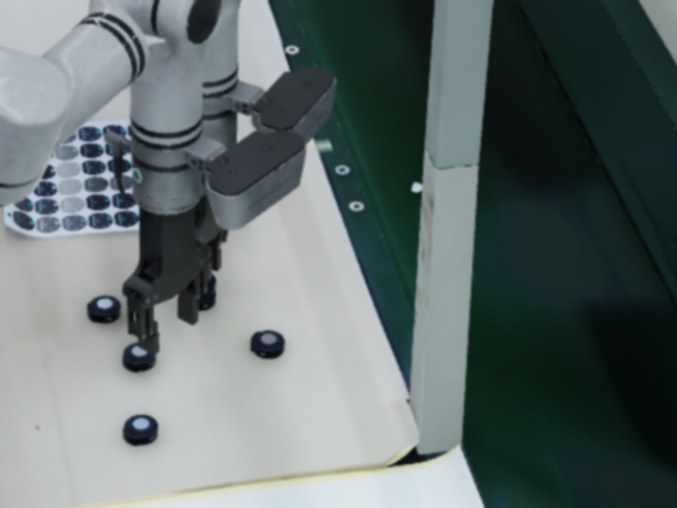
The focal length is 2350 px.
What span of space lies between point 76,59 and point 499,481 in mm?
562

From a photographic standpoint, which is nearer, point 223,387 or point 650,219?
point 223,387

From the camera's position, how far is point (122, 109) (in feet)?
7.852

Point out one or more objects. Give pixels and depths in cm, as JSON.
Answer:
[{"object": "round black puck", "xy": [98, 309], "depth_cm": 212.4}]

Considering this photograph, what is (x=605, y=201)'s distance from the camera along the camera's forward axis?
231.4 centimetres

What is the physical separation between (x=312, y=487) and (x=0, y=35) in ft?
2.471

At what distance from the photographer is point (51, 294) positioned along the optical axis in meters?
2.158

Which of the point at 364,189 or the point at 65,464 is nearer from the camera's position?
the point at 65,464

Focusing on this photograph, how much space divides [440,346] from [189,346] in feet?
0.908

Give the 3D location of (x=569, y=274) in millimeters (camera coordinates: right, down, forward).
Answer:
(218, 19, 2222)

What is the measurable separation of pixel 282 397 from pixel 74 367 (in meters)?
0.189

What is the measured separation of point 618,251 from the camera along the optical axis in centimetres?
225.1

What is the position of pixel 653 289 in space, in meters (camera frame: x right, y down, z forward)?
(0.296, 0.034, 2.208)

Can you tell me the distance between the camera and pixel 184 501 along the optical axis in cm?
195.3

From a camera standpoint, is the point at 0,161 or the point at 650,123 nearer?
the point at 0,161

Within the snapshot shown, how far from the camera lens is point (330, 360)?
2.099 metres

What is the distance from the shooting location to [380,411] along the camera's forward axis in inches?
80.46

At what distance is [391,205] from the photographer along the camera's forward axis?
7.535ft
